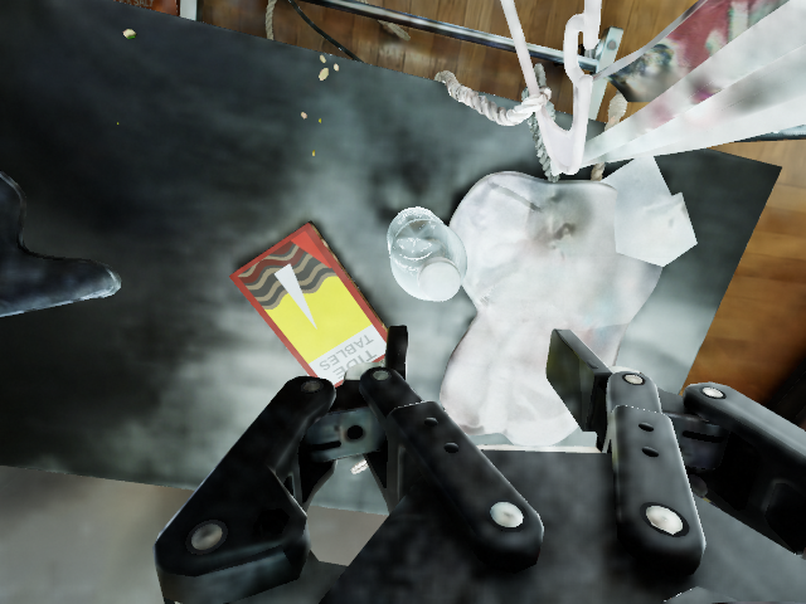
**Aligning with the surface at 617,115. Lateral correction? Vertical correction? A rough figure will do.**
0.19 m right, 0.11 m up

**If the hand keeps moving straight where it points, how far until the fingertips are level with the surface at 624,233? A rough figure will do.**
0.31 m

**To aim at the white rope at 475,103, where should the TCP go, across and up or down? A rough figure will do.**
0.03 m right, 0.11 m up

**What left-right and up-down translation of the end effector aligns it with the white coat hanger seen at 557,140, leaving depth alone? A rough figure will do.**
0.08 m right, 0.08 m up

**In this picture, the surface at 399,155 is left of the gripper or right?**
left

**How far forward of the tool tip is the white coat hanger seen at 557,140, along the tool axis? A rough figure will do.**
0.17 m

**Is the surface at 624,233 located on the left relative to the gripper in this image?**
nope

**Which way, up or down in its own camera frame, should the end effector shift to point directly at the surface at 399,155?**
up

